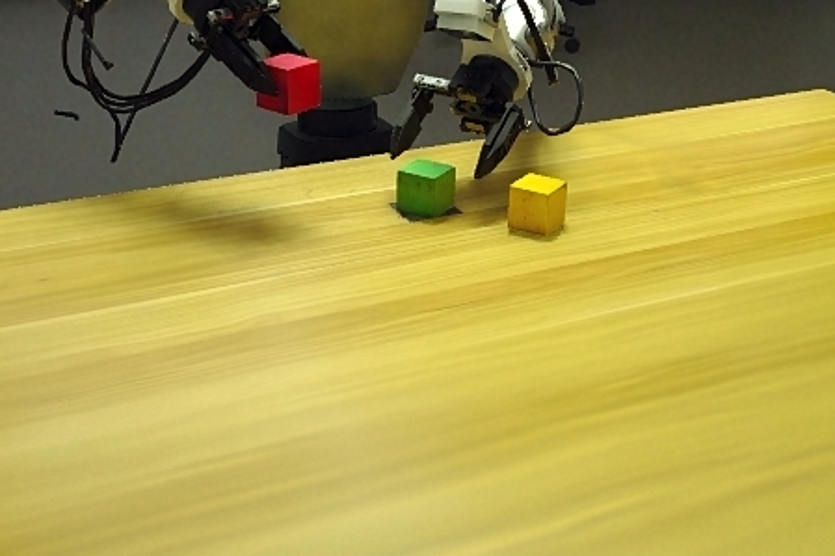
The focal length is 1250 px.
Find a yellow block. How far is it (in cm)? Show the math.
Location: (543, 214)
Edge pixels: (534, 234), (540, 174)
Size in pixels = √((540 − 534)² + (234 − 174)²) = 60 px
True size ≈ 5.5 cm
Depth = focal length × true size ÷ size in pixels = 1250 × 5.5 ÷ 60 = 114.6 cm
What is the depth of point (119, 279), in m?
1.002
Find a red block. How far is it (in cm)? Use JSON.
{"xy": [302, 84], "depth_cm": 105.7}
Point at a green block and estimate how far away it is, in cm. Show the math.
Location: (434, 183)
Edge pixels: (396, 188), (455, 188)
Size in pixels = 455 − 396 = 59 px
True size ≈ 5.4 cm
Depth = focal length × true size ÷ size in pixels = 1250 × 5.4 ÷ 59 = 114.4 cm
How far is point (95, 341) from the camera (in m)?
0.908
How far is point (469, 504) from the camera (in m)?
0.735
